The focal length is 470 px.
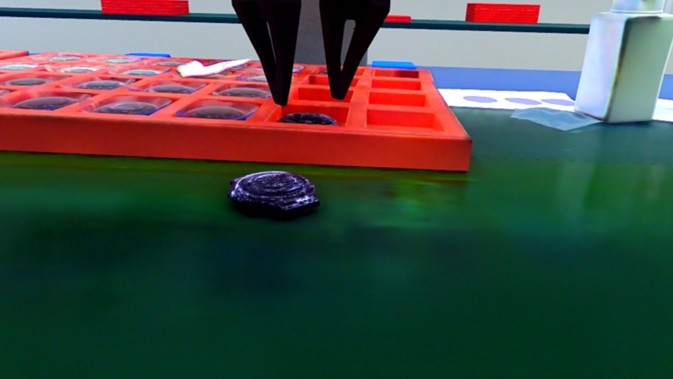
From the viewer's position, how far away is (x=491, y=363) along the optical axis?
149mm

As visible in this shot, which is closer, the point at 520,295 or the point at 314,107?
the point at 520,295

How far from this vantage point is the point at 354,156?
322mm

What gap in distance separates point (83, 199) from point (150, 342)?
0.463ft

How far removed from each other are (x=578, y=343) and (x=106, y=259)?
188 mm

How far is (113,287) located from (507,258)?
16.7 cm

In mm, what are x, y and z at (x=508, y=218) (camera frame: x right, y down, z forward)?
(93, 15, 254)

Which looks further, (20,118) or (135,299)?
(20,118)

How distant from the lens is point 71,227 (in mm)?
229

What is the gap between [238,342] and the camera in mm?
155

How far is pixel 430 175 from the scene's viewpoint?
1.033ft

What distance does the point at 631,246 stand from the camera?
0.743 feet

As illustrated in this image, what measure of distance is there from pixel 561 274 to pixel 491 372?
76 millimetres

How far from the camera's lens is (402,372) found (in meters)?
0.14

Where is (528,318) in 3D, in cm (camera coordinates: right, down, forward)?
(7.0, 4.7, 17.1)

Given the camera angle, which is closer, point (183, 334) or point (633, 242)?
point (183, 334)

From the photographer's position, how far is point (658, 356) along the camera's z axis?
0.15 metres
